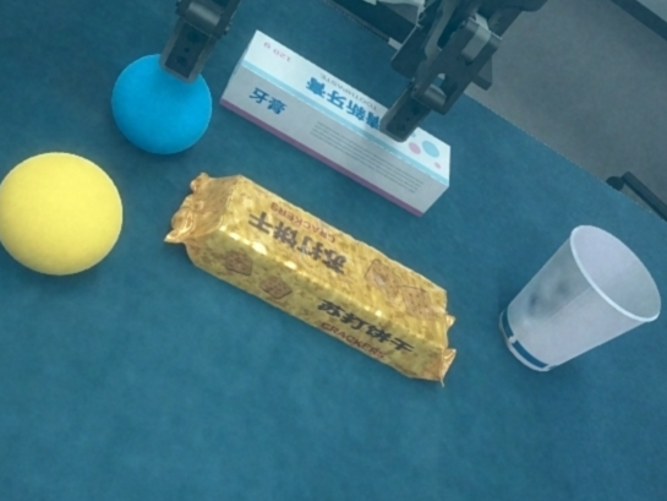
What's the extra depth of the white cup at column 594, row 276 beyond the blue ball at column 140, row 101? A rough figure will do.
5 inches behind.

i need the depth for the gold cookie pack at column 242, row 232
A rough figure will do.
That's 17 inches.

Say which is nearer to the lens: the yellow ball at column 53, row 213 or the spot at pixel column 462, row 333.
The yellow ball at column 53, row 213 sits closer.

If I drew a straight line from the white cup at column 594, row 276 to the gold cookie pack at column 242, row 232, how long would it be? A rough figure will do.
Roughly 11 inches.

Which one is deeper in the image, the spot at pixel column 597, row 390 or the spot at pixel column 91, row 192?
My answer is the spot at pixel column 597, row 390.

What is the distance between the camera and the spot at pixel column 7, row 169? A rough figure will do.
The spot at pixel column 7, row 169 sits about 16 inches away.

Tell me the distance from the viewpoint to the spot at pixel column 64, row 3. A rough figure will do.
It's 21 inches away.

